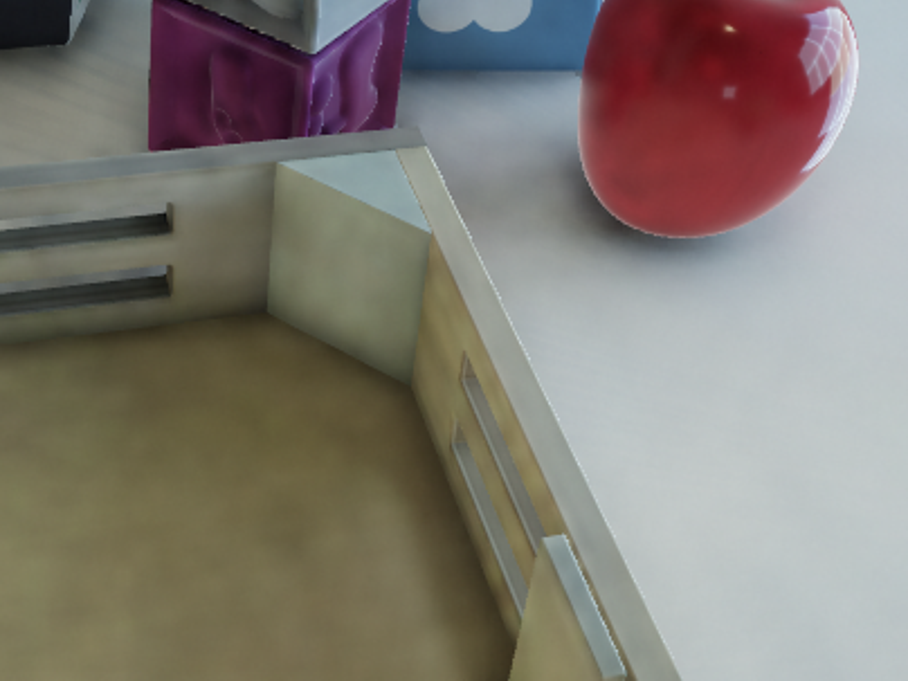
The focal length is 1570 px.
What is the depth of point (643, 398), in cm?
39.4
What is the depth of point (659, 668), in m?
0.268
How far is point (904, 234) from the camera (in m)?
0.450
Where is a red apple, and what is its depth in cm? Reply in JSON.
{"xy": [695, 46], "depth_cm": 40.4}
